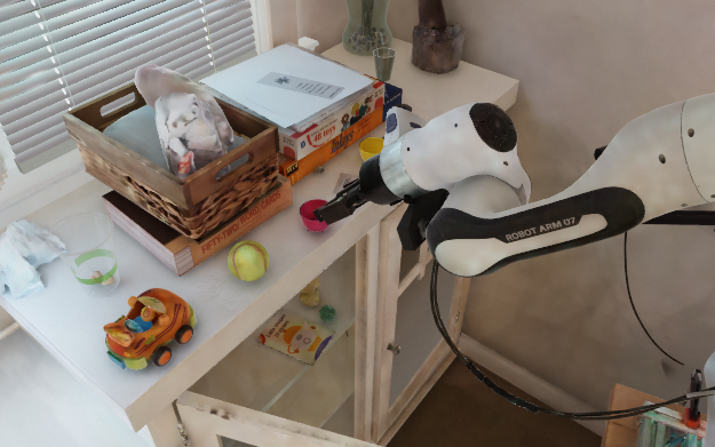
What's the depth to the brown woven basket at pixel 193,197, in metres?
0.86

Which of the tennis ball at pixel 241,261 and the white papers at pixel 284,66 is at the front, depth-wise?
tennis ball

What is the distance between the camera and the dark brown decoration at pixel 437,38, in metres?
1.41

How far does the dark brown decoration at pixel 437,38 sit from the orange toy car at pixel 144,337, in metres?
0.97

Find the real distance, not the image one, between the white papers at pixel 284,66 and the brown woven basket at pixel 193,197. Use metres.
0.48

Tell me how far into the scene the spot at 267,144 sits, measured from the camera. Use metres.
0.95

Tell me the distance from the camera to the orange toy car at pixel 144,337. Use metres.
0.81

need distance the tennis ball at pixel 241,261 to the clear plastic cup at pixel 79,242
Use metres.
0.25

